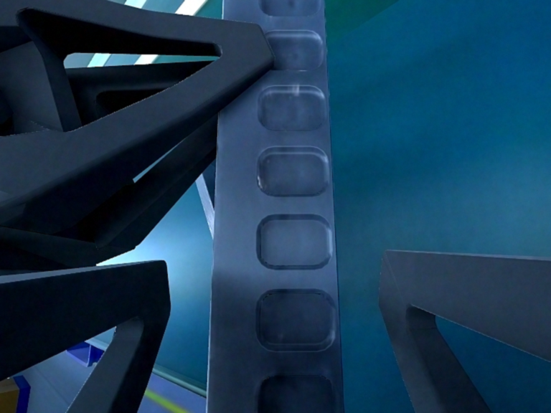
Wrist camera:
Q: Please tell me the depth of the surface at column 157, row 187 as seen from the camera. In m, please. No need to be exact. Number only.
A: 0.10
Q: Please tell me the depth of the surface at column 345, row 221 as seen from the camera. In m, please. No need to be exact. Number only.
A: 0.17
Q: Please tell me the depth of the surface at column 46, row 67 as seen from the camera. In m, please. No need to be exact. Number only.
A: 0.08
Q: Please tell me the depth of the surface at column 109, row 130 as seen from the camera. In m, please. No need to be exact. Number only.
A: 0.07
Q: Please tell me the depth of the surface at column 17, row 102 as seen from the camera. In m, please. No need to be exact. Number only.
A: 0.07
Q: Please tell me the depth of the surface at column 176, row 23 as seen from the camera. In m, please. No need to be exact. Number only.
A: 0.09
